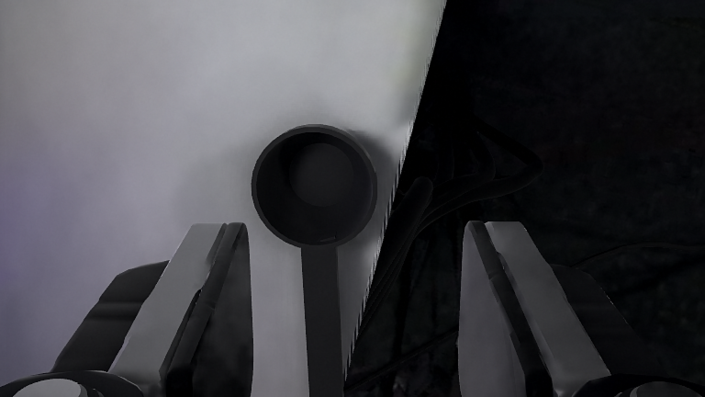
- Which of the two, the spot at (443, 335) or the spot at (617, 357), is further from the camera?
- The spot at (443, 335)
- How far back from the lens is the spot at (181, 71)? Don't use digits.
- One hundred fifty-two millimetres
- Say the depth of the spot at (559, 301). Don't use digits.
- Sixty-five millimetres
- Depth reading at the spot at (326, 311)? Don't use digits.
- One hundred fifty-one millimetres
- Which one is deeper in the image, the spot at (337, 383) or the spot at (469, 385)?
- The spot at (337, 383)
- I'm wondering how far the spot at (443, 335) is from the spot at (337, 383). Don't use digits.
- Eight hundred forty-six millimetres
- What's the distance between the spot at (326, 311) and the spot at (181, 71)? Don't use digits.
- Fifty-seven millimetres
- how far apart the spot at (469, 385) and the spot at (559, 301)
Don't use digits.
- Twenty-two millimetres
